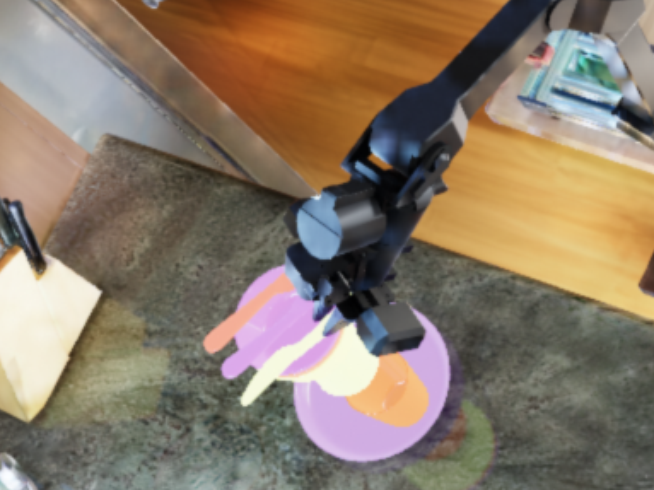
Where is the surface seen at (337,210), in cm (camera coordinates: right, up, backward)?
(0.9, 3.1, -190.6)

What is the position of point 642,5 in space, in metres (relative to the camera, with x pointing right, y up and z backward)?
(0.305, 0.231, -2.050)

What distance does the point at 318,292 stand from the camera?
197.8cm

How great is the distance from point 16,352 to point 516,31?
786mm

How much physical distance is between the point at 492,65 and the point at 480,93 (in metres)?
0.028

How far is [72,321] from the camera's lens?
8.222ft

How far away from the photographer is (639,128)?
2224 mm

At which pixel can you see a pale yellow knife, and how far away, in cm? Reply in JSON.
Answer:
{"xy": [270, 371], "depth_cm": 211.9}

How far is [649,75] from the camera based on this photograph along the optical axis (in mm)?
2164

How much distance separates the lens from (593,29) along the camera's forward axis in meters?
2.002

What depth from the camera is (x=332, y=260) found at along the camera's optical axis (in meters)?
1.994

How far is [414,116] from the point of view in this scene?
1.934m

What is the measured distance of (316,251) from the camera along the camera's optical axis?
1.932 meters
